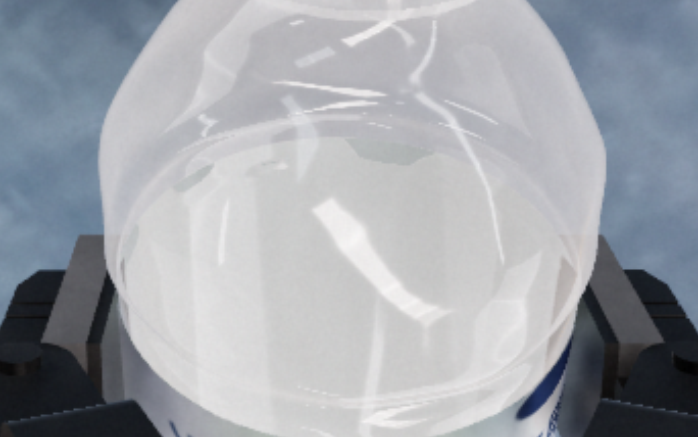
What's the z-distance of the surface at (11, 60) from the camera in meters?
0.344 m
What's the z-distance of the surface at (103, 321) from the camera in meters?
0.170 m
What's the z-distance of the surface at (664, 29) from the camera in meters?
0.345 m
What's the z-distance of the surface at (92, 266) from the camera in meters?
0.185 m
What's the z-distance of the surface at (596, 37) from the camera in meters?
0.346 m
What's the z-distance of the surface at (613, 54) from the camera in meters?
0.347 m
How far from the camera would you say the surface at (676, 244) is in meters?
0.371 m
